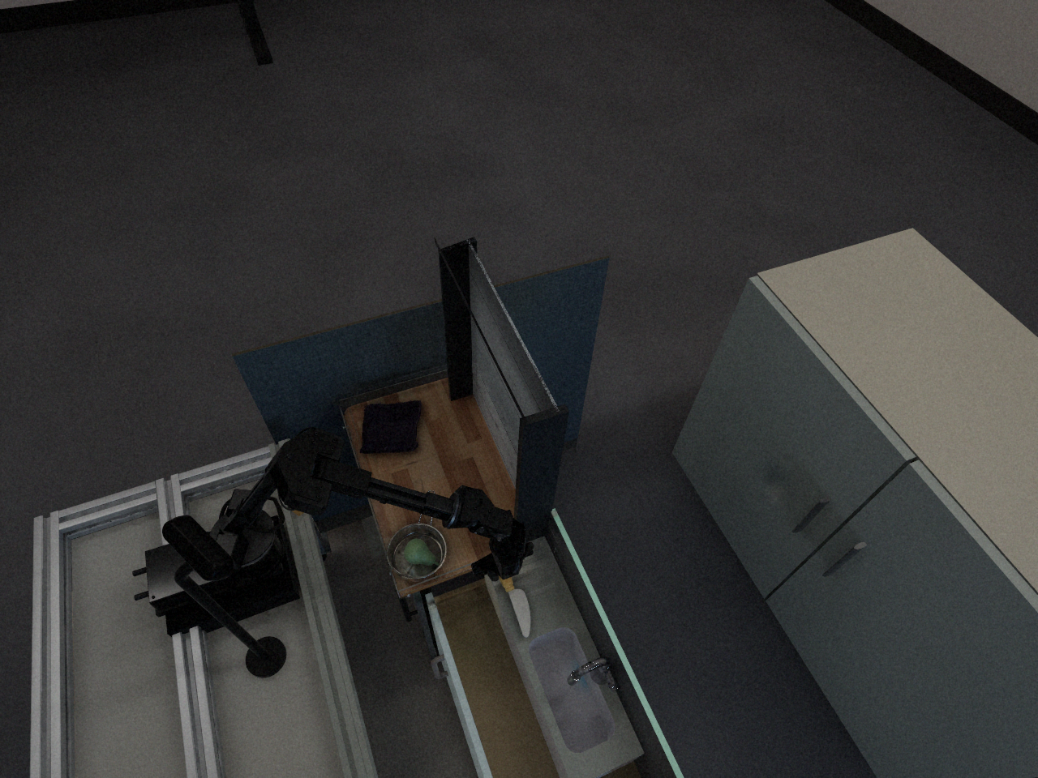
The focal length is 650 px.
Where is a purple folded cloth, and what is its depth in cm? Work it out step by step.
Pixel: (378, 421)
Endpoints: (362, 428), (416, 426)
Span in the image = √((416 − 362)² + (428 − 426)²) = 54 px
Real span ≈ 10.2 cm
Distance from the camera = focal length × real span ÷ span in the image = 650 × 10.2 ÷ 54 = 122.8 cm
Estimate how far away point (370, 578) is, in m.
1.574
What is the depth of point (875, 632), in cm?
119.7
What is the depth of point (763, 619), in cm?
154.9
